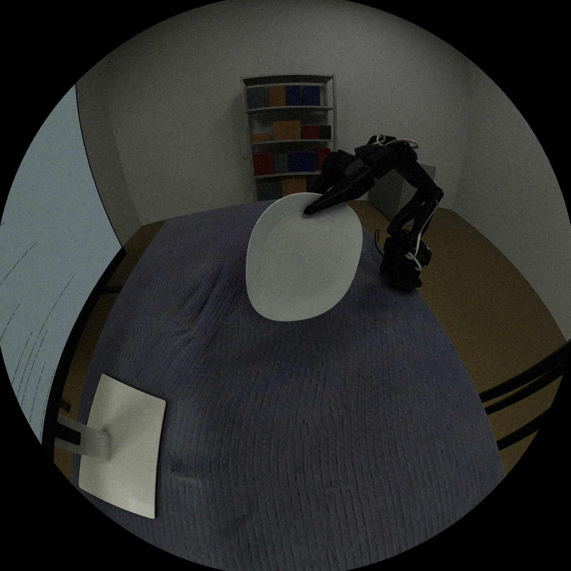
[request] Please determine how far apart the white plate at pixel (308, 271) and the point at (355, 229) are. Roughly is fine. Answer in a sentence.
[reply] I'd say 10 cm.
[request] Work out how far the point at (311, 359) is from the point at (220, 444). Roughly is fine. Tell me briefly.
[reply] Best guess: 20 cm.
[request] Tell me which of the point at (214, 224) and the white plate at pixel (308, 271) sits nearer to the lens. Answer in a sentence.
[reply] The white plate at pixel (308, 271) is in front.
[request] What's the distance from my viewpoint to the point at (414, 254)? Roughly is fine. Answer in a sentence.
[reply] The depth is 40 cm.
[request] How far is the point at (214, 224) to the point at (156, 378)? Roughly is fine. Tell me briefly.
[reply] Looks like 59 cm.
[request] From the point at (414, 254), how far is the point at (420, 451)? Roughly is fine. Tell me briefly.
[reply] Roughly 40 cm.
